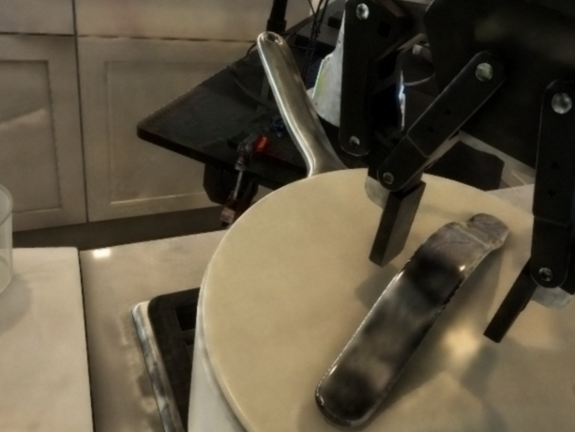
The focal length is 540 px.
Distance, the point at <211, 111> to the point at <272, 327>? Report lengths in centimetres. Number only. 82.3
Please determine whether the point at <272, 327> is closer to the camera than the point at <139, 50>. Yes
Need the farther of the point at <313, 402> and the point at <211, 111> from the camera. point at <211, 111>
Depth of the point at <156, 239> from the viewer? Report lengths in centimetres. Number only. 184.4
